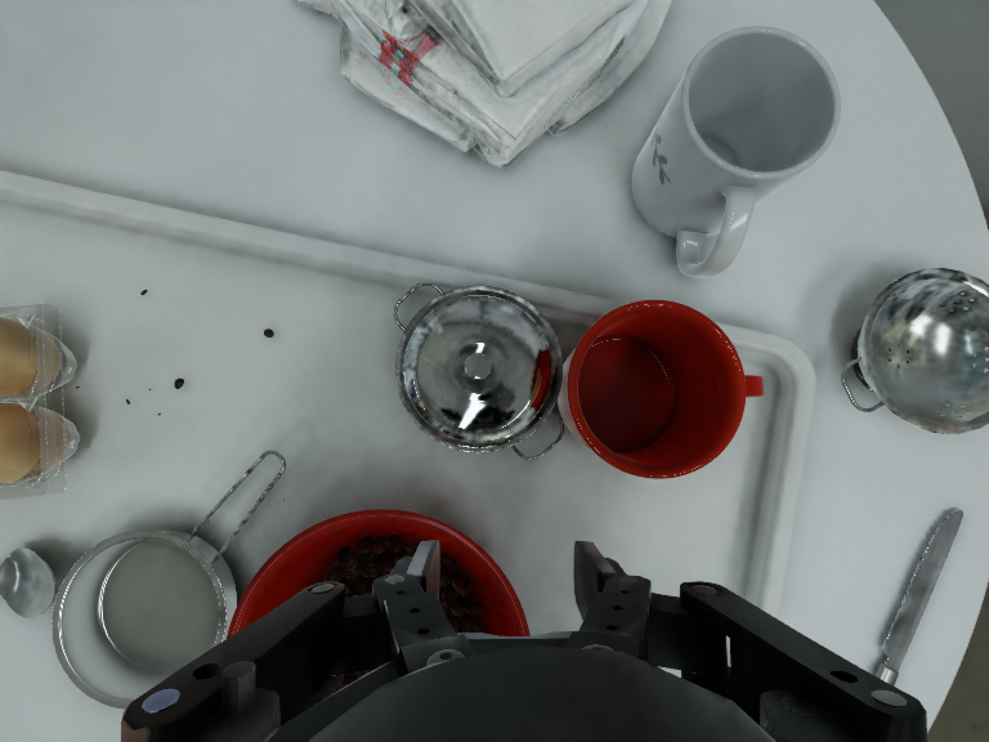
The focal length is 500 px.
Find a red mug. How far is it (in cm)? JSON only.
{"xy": [639, 406], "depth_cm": 33.0}
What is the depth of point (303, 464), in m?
0.326
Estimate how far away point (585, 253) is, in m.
0.346
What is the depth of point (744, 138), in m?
0.328
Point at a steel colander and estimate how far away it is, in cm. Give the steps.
Location: (903, 389)
Edge pixels: (914, 272), (914, 426)
Apparent span = 426 - 272 = 154 px
True span ≈ 9.4 cm
Distance from the camera = focal length × true span / apparent span = 500 × 9.4 / 154 = 30.5 cm
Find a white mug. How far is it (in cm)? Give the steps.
Location: (773, 83)
Edge pixels: (672, 96), (780, 186)
Apparent span = √((780 - 672)² + (186 - 96)²) = 141 px
True span ≈ 7.4 cm
Distance from the camera = focal length × true span / apparent span = 500 × 7.4 / 141 = 26.2 cm
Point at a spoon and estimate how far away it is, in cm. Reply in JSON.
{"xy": [35, 579], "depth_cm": 31.1}
